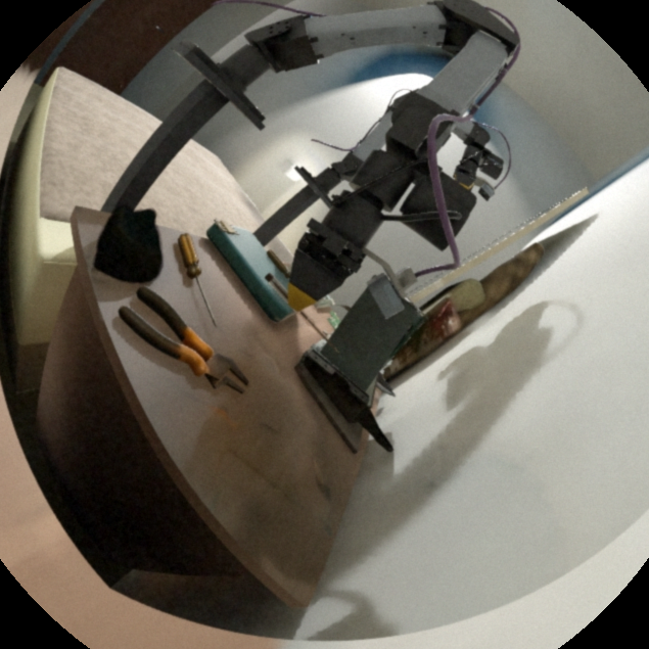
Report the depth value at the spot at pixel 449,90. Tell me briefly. Seen from the camera, the spot at pixel 449,90 lies at a depth of 8.2 inches.
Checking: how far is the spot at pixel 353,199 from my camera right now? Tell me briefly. Seen from the camera, the spot at pixel 353,199 lies at a depth of 10.1 inches.
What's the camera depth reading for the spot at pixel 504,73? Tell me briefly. The estimated depth of the spot at pixel 504,73 from the camera is 7.7 inches.
